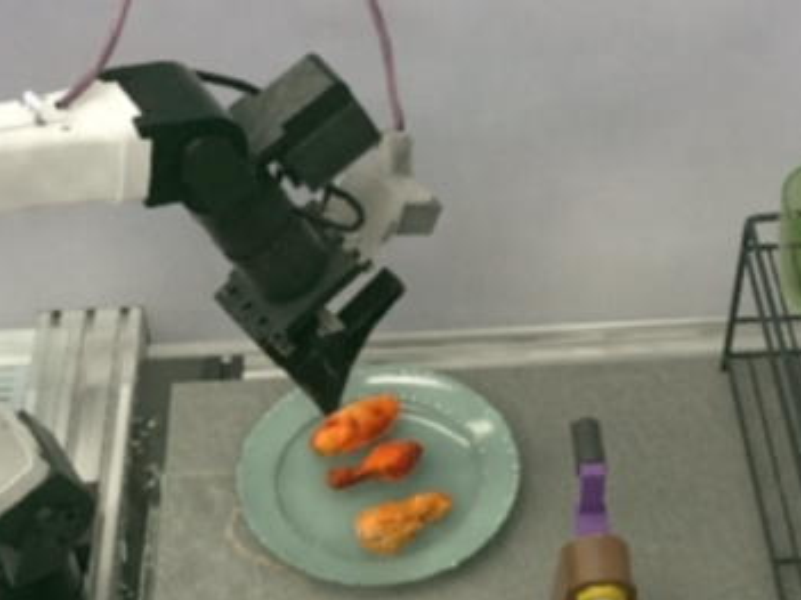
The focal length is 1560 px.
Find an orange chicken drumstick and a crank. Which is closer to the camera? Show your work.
Orange chicken drumstick: pixel (391, 461), depth: about 121.1 cm
Crank: pixel (594, 523), depth: about 105.8 cm
Depths: 105.8 < 121.1
Answer: crank
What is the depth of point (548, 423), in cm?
128.0
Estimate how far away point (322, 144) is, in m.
0.982
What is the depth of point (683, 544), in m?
1.197
